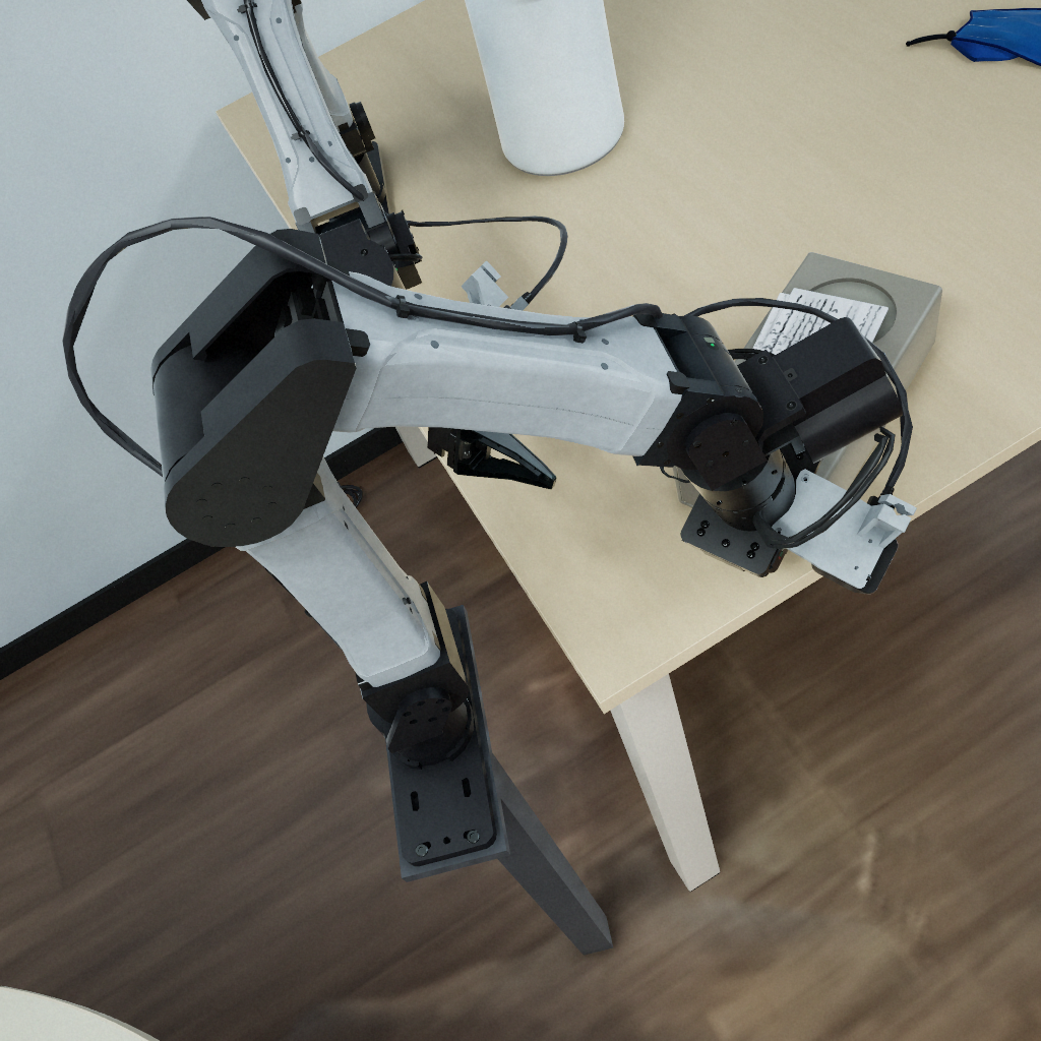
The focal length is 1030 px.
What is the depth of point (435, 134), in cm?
124.1
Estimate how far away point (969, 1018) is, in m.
1.27
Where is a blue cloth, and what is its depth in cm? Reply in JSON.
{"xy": [979, 43], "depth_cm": 109.4}
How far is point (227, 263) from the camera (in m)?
1.56
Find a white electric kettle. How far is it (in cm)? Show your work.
Position in the image: (529, 57)
Endpoints: (489, 92), (614, 69)
Span in the image = √((614 - 489)² + (92 - 69)²) = 127 px
True span ≈ 13.5 cm
Depth = focal length · true span / span in the image = 1030 · 13.5 / 127 = 109.5 cm
